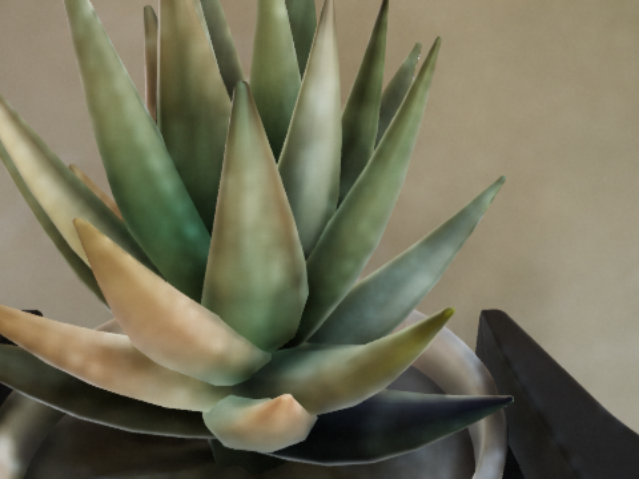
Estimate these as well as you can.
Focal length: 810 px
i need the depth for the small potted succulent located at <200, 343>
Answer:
roughly 7.1cm
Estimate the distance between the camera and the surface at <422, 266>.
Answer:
roughly 8.4cm
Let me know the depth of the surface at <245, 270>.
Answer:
roughly 6.9cm
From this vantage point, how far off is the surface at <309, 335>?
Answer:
roughly 8.7cm
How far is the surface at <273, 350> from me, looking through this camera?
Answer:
roughly 8.4cm
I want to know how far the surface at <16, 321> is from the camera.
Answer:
roughly 7.0cm
